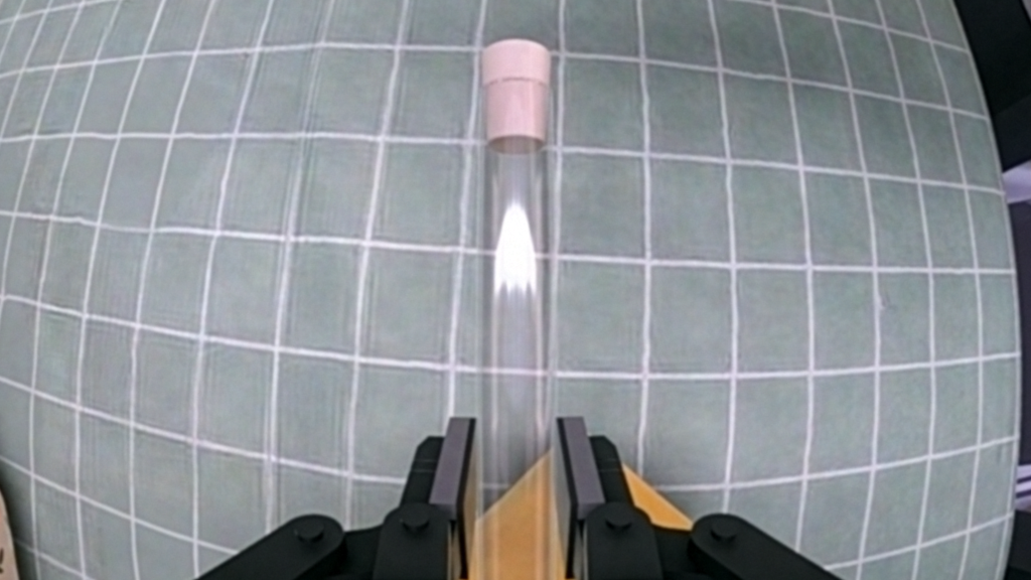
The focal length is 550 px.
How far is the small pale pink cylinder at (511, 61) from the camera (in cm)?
15.1
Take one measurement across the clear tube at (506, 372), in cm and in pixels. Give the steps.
Real size ≈ 1.9 cm
Edges: (476, 372), (556, 372)
Apparent size = 556 − 476 = 80 px
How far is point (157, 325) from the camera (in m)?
0.212
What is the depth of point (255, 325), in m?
0.214
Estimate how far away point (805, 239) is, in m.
0.227
